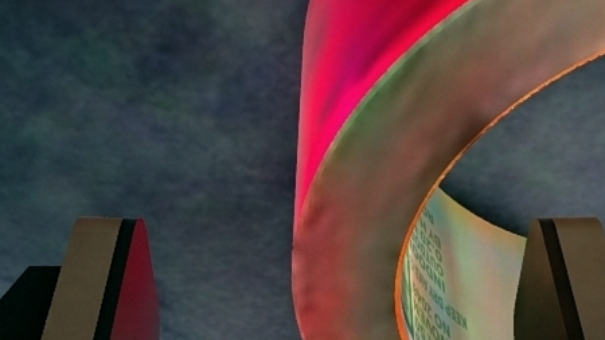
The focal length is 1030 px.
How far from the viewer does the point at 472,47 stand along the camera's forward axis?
0.313 feet

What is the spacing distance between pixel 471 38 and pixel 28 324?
5.3 cm

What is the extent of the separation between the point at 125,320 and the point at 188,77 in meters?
0.055

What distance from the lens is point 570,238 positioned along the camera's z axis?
108 mm

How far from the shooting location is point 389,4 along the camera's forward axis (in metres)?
0.105

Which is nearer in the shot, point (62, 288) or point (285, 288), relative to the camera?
point (62, 288)

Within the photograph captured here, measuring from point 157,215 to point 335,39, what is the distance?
65 millimetres

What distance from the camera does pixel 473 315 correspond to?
15.0cm

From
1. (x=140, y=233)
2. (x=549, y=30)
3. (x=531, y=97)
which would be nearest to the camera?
(x=549, y=30)

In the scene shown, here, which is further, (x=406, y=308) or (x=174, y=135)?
(x=174, y=135)

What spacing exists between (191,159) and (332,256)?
0.179ft

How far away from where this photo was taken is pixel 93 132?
16.0 centimetres

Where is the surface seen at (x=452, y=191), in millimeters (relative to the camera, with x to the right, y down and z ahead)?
(24, 3, 166)

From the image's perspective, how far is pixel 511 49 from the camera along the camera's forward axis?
0.312ft

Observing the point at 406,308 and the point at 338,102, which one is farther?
the point at 406,308

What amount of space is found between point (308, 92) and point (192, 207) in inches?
2.06

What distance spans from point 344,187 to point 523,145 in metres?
0.061

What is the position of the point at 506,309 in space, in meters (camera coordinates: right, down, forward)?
(0.031, 0.021, 0.156)

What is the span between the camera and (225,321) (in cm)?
18.9

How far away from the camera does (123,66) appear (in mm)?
152

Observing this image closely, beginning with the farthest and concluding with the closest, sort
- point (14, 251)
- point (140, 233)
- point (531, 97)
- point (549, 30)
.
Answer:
point (14, 251) > point (531, 97) > point (140, 233) > point (549, 30)

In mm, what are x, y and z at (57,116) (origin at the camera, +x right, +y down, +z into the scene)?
(-37, -8, 158)

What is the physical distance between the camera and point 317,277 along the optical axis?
0.116 metres
